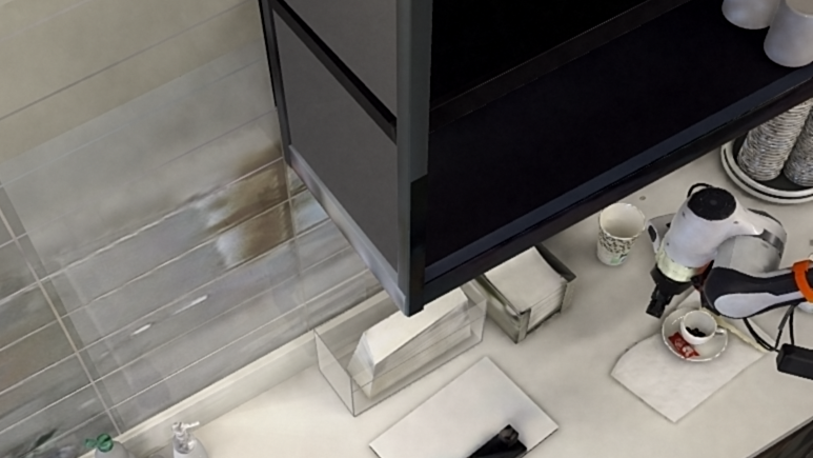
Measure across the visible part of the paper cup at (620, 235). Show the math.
Physical size ≈ 12.6 cm
Opposite edges: (620, 264), (622, 203)
Apparent size = √((622 − 620)² + (264 − 203)²) = 61 px
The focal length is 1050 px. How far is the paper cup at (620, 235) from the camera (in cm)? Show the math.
Distance = focal length × physical size / apparent size = 1050 × 12.6 / 61 = 216.9 cm
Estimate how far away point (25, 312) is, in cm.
153.8
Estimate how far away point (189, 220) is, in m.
1.574
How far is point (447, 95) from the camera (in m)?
1.137
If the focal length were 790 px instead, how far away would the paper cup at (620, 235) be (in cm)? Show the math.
Distance = focal length × physical size / apparent size = 790 × 12.6 / 61 = 163.2 cm
